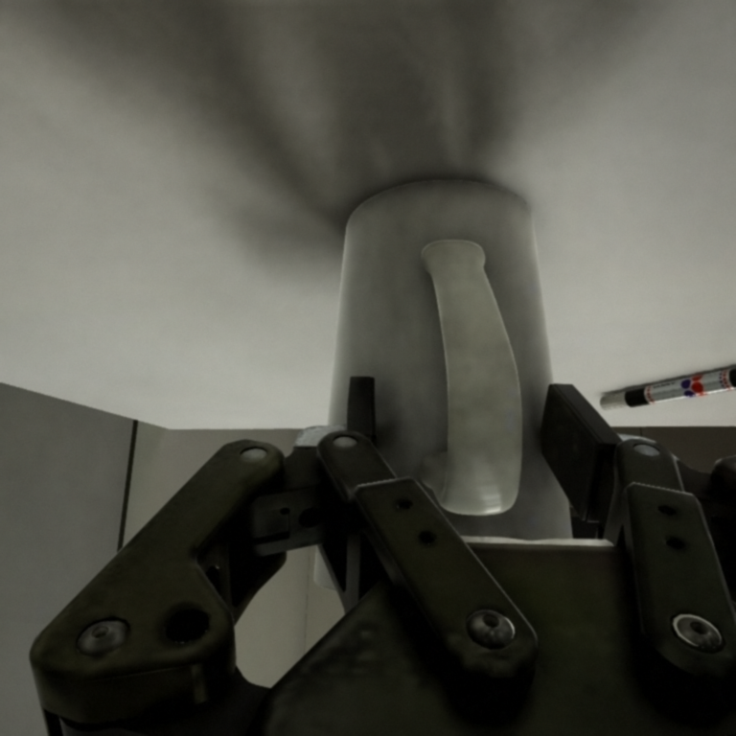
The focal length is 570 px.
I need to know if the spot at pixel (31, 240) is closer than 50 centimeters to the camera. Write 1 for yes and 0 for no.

1

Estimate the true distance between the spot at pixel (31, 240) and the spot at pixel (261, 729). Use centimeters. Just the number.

23.0

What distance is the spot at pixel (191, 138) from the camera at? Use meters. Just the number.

0.168

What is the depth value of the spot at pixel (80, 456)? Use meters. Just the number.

1.082

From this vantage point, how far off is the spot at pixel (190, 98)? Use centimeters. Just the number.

15.1

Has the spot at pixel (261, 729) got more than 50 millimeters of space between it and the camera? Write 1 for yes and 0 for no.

1

